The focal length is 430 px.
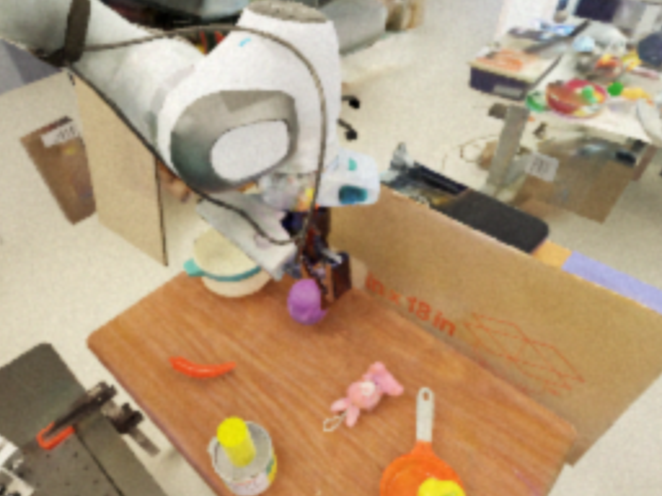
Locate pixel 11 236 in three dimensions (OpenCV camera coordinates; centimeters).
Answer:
(-144.8, -4.2, 191.7)

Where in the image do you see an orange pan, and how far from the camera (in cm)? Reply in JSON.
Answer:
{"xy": [394, 479], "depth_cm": 47.3}

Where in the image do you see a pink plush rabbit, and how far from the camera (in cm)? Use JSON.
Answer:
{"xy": [373, 386], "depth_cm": 52.5}

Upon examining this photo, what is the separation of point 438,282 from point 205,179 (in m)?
0.377

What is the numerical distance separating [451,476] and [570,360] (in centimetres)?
21.0

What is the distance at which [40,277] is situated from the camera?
1.734m

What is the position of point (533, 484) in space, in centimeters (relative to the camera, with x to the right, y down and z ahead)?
(23.0, 27.1, 47.3)

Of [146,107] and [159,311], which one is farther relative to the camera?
[159,311]

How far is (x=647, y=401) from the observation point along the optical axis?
1337mm

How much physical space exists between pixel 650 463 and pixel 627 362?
103.9 cm

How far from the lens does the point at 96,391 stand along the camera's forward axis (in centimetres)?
55.7

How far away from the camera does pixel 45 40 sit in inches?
13.13

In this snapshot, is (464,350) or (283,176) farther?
(464,350)

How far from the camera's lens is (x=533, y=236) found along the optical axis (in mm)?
911

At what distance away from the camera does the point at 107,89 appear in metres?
0.390

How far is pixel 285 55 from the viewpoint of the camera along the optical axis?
0.351 m

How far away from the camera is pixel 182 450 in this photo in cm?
50.2

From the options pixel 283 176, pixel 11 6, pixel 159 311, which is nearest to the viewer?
pixel 11 6

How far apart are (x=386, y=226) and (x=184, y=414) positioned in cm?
37.6
